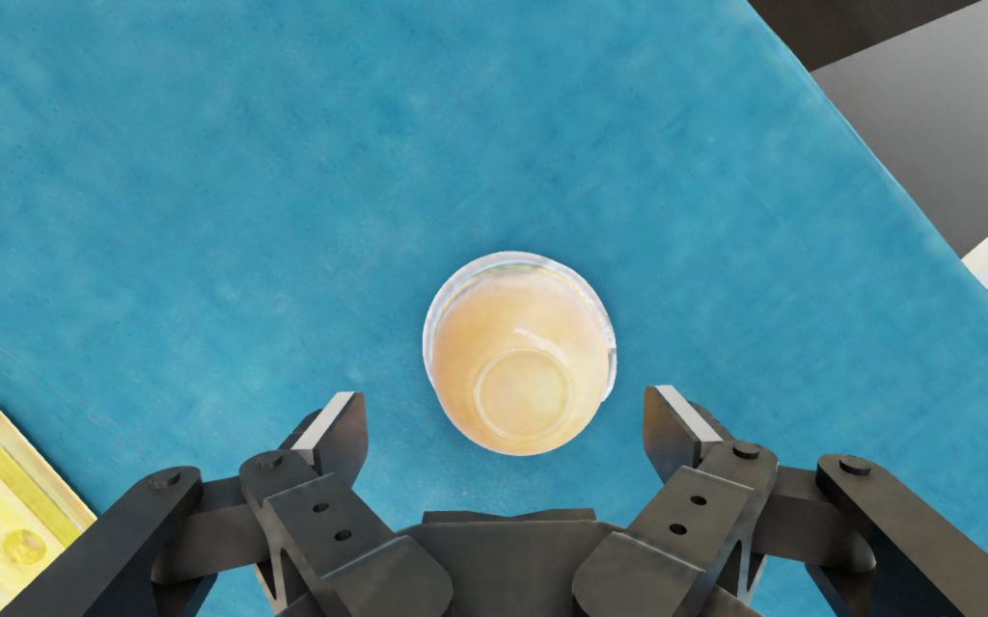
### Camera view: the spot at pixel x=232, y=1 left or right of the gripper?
Left, as far as I can tell.

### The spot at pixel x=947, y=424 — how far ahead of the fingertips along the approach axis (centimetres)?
The spot at pixel x=947, y=424: 8 centimetres.

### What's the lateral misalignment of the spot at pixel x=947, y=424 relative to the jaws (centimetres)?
Probably 22 centimetres right.

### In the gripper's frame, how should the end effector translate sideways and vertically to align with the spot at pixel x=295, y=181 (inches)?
You'd move 4 inches left and 3 inches up.

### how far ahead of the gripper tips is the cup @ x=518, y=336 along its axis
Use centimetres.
Roughly 2 centimetres ahead of the tips.

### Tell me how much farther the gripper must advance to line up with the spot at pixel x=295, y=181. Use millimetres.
77 millimetres more.

